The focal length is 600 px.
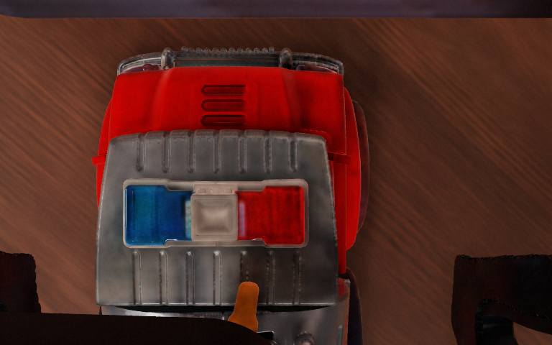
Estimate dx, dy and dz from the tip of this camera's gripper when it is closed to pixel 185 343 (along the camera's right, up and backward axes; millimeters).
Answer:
(0, 14, 83)

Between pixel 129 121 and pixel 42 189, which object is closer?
pixel 129 121

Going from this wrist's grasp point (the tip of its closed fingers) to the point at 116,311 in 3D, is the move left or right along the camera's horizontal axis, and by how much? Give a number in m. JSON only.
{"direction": "left", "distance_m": 0.022}

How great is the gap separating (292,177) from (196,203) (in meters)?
0.017

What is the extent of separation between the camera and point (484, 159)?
6.49 inches

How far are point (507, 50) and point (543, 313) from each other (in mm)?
102

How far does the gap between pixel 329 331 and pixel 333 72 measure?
0.057 metres

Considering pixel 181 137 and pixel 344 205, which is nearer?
pixel 181 137

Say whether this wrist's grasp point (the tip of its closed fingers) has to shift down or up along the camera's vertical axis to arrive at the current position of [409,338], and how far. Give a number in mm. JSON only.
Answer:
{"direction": "down", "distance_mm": 23}

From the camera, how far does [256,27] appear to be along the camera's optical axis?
16.2 cm

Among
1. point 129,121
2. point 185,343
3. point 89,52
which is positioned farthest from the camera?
point 89,52

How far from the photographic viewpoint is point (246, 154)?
0.098 metres

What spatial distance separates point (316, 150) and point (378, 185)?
0.070m

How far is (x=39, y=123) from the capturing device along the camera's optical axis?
163 millimetres

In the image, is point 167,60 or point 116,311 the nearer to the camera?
point 116,311

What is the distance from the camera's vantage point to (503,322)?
0.344 ft

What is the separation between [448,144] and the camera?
6.48 inches

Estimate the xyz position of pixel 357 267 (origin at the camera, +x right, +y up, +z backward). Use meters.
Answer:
(0.023, -0.027, -0.166)

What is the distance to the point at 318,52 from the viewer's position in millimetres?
163

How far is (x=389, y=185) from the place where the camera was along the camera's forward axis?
0.165 metres

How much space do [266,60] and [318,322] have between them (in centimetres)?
5.6

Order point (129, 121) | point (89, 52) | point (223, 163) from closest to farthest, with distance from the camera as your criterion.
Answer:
1. point (223, 163)
2. point (129, 121)
3. point (89, 52)

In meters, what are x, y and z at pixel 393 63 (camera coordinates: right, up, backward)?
(0.032, 0.030, -0.163)

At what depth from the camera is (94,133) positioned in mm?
163

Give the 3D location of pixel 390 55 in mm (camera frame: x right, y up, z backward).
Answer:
(31, 32, -163)

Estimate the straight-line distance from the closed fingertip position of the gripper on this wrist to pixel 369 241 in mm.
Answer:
57

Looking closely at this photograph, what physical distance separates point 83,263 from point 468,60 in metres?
0.120
